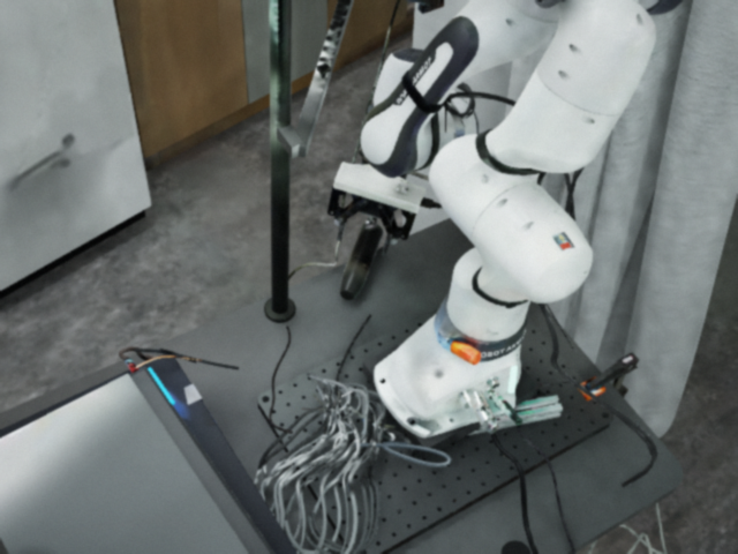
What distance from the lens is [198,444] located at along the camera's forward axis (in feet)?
4.34

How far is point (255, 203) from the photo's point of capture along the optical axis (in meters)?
2.91

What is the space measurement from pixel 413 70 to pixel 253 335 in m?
0.52

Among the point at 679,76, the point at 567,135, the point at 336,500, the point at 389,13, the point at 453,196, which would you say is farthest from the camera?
the point at 389,13

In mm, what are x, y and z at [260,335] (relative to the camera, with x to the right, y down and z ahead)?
(-174, 93, 1599)

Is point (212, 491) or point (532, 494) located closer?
point (212, 491)

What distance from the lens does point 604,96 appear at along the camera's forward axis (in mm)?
1082

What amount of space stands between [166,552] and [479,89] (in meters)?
1.12

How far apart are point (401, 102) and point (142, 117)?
61.50 inches

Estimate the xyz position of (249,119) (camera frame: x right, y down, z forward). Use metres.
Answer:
(-0.372, -0.490, 3.123)

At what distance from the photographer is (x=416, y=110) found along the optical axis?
1.31 metres

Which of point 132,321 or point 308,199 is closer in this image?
point 132,321

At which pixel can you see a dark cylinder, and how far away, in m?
(370, 245), 1.678 m

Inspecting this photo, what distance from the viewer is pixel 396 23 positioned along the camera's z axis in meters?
3.24

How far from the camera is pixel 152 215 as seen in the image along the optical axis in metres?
2.87

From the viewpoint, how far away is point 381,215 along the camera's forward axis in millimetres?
1592

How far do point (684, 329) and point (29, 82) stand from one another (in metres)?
1.51

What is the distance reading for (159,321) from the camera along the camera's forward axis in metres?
2.65
